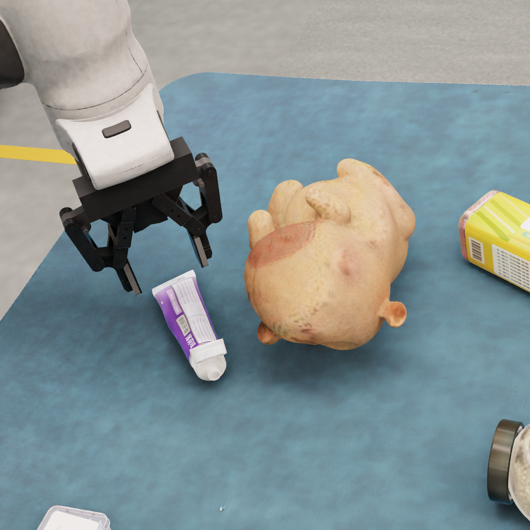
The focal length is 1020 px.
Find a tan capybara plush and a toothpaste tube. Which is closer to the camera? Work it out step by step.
Tan capybara plush: pixel (315, 259), depth ≈ 84.2 cm
Toothpaste tube: pixel (177, 313), depth ≈ 100.2 cm
Comparison: 84.2 < 100.2
Closer: tan capybara plush
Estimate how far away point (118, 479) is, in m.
0.91
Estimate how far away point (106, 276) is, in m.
1.11
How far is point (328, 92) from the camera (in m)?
1.27
